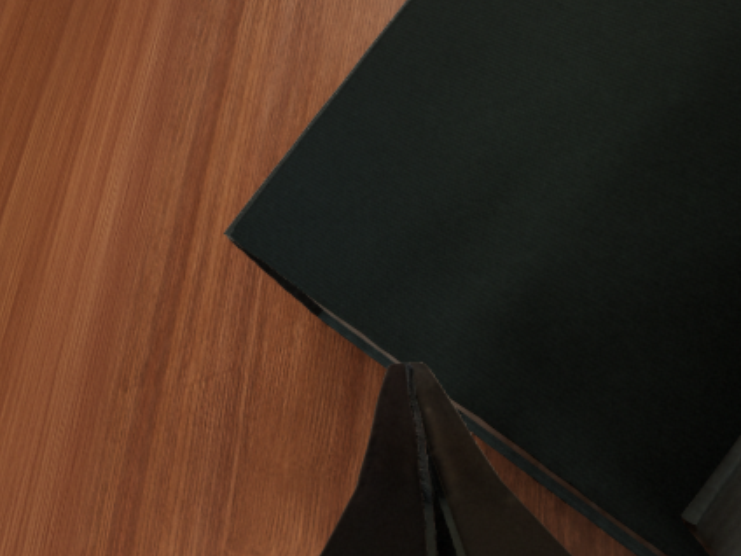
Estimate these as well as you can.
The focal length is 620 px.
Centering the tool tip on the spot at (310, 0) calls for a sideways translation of 1.2 inches to the left.
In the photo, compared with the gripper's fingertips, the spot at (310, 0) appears higher.
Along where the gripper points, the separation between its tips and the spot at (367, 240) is 3.1 inches.
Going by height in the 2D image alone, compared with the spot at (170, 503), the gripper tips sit higher.
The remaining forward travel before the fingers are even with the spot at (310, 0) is 11.6 inches.
